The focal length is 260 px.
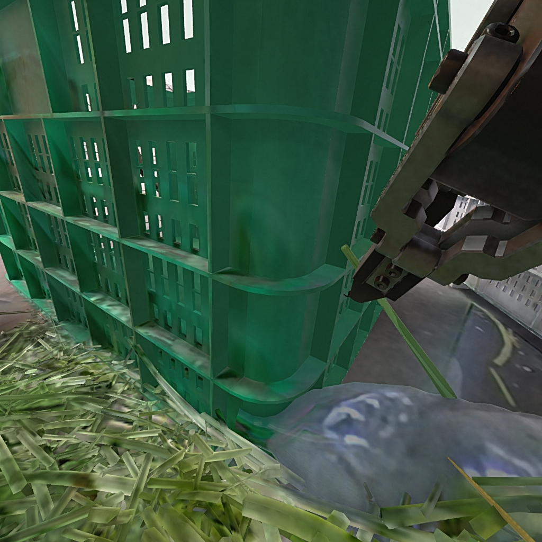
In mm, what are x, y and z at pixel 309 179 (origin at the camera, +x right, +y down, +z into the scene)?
(20, -47, 135)

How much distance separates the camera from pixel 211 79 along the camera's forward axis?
0.12 meters

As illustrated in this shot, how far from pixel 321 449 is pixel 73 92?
31.6 centimetres

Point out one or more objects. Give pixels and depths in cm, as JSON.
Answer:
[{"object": "long green leaf", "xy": [442, 386], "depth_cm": 20.1}, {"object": "yellowish wilted leaf", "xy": [526, 538], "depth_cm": 9.9}]

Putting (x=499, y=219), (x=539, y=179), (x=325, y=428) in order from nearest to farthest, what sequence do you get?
(x=539, y=179) → (x=499, y=219) → (x=325, y=428)

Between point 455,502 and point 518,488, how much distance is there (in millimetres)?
54

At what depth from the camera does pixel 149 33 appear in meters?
0.15

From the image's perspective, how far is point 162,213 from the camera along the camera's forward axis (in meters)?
0.19

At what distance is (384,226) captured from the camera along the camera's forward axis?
73mm

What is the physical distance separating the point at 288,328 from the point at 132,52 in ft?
0.64

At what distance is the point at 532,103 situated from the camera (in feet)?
0.11

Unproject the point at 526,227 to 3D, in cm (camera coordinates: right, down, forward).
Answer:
(6.2, -1.0, 6.4)

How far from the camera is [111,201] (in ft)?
0.72

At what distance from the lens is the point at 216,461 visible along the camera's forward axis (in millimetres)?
153

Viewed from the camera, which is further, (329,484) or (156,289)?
(156,289)

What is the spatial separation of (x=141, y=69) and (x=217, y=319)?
0.522 ft

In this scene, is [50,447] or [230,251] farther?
[50,447]

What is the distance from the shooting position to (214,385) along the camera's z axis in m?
0.19
